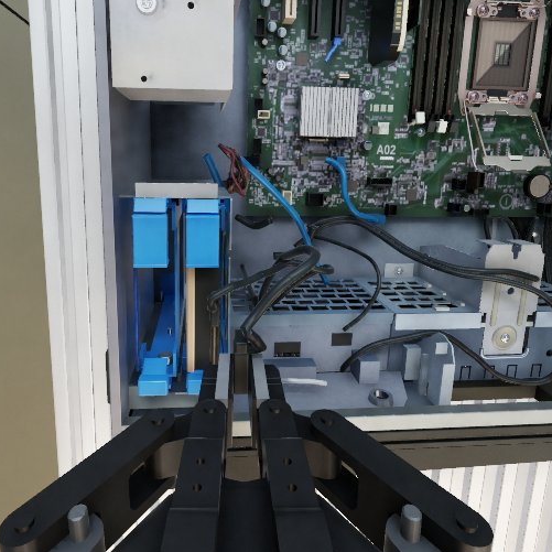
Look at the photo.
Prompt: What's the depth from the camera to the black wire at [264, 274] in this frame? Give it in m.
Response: 0.229 m.

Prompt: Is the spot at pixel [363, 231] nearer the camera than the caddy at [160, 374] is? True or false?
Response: False.

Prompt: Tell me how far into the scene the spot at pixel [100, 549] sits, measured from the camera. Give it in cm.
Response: 11.3 cm.

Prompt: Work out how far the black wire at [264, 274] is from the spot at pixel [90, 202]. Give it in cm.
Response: 21.8 cm.

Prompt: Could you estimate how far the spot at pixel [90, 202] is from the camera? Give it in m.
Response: 0.353 m.

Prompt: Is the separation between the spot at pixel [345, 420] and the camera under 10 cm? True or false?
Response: False.

